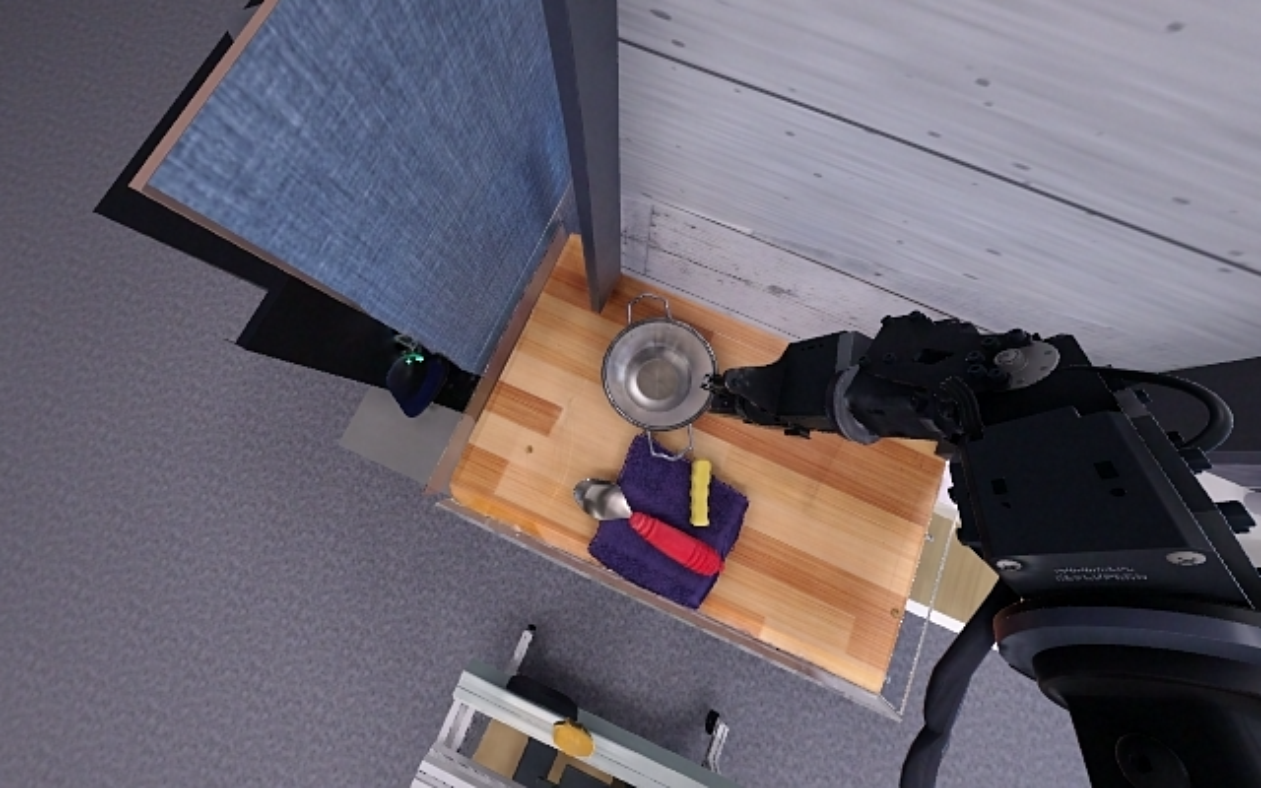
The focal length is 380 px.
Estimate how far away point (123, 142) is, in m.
1.050
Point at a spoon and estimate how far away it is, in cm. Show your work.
Location: (594, 499)
Endpoints: (575, 485), (724, 565)
Apparent span = sqrt((724 - 575)^2 + (565 - 485)^2) = 169 px
Actual span ≈ 13.6 cm
Depth = focal length * actual span / apparent span = 380 * 13.6 / 169 = 30.6 cm
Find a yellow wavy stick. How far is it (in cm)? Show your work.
Location: (700, 497)
Endpoints: (698, 525), (701, 459)
Apparent span = sqrt((701 - 698)^2 + (525 - 459)^2) = 66 px
Actual span ≈ 5.2 cm
Depth = focal length * actual span / apparent span = 380 * 5.2 / 66 = 29.9 cm
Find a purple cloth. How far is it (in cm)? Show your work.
Location: (659, 497)
Endpoints: (624, 464), (740, 530)
Apparent span = sqrt((740 - 624)^2 + (530 - 464)^2) = 133 px
Actual span ≈ 11.0 cm
Depth = focal length * actual span / apparent span = 380 * 11.0 / 133 = 31.4 cm
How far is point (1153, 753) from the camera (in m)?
0.064
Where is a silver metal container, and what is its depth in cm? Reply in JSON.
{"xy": [659, 369], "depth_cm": 34.5}
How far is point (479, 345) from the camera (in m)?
0.332
